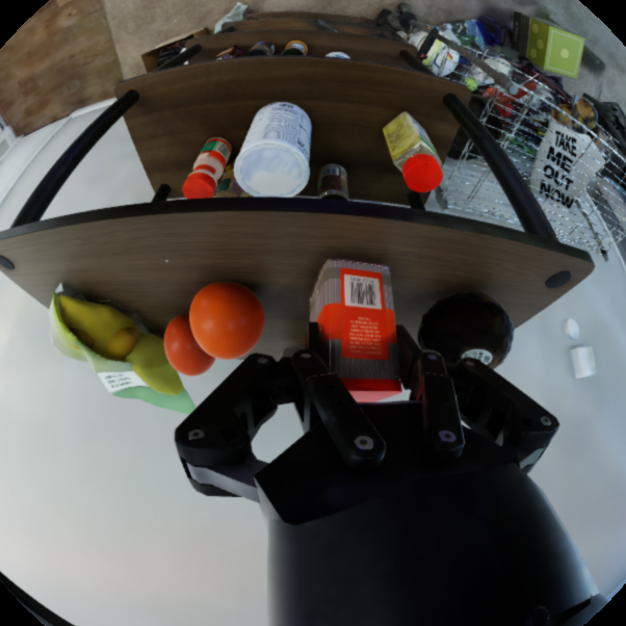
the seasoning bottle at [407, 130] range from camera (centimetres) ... 34.5
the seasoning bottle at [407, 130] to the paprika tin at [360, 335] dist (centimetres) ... 36.2
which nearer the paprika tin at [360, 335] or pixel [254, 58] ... paprika tin at [360, 335]
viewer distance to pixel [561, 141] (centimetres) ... 59.6
